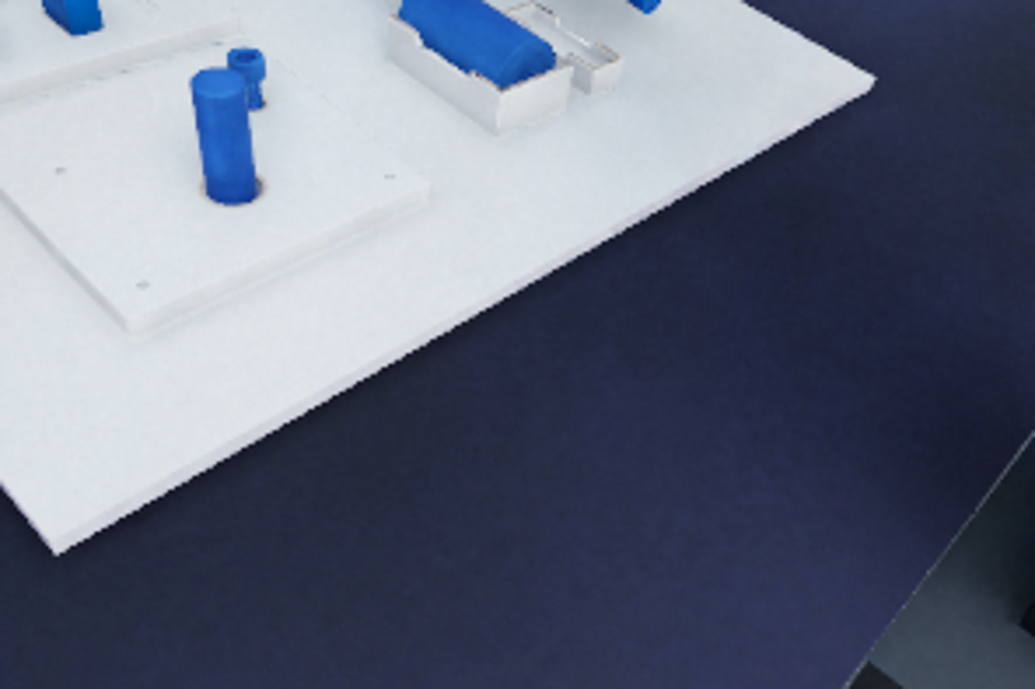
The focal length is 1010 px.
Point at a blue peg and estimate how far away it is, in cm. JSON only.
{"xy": [236, 187], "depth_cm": 32.1}
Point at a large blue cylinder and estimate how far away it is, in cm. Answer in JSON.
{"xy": [445, 26], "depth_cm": 38.6}
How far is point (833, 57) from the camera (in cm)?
47.5
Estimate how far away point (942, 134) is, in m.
0.456
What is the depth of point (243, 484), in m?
0.271
